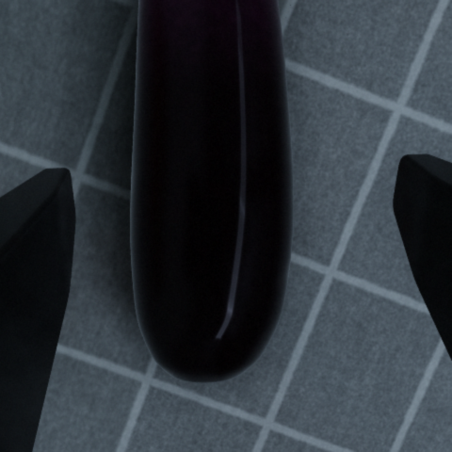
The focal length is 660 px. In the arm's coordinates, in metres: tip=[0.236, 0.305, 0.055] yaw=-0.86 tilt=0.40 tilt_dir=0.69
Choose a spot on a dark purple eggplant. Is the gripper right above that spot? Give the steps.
Dark purple eggplant: pixel (224, 49)
Going straight down, the gripper lands at: (219, 179)
Error right in the picture ≈ 0.002 m
Error up in the picture ≈ 0.027 m
Picture right, in the arm's axes = (cos(yaw), sin(yaw)) = (cos(-0.86), sin(-0.86)) = (0.652, -0.758)
Picture up, in the arm's axes = (-sin(yaw), cos(yaw)) = (0.758, 0.652)
Move = error right * picture right + error up * picture up = 0.002 * (0.652, -0.758) + 0.027 * (0.758, 0.652) = (0.022, 0.016) m
New position = tip + move = (0.236, 0.305) + (0.022, 0.016) = (0.258, 0.321) m
Length of the move = sqrt(0.022^2 + 0.016^2) = 0.027 m
Lined up (within 0.02 m)? 0.027 >= 0.02, so no
